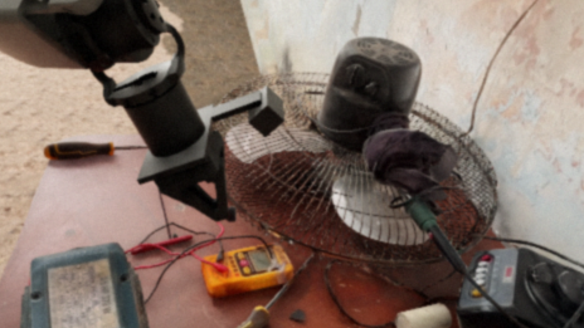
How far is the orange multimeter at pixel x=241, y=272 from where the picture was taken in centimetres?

54.6 cm.

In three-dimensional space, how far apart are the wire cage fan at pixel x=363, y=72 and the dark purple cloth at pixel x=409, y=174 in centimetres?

15.1 cm.

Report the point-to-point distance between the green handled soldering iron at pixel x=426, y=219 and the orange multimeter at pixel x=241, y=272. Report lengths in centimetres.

22.2 cm.

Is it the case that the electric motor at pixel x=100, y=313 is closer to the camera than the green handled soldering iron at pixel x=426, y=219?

Yep.

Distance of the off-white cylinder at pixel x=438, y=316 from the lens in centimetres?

53.9 cm.

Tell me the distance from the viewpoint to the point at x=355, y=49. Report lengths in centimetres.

61.9 cm.

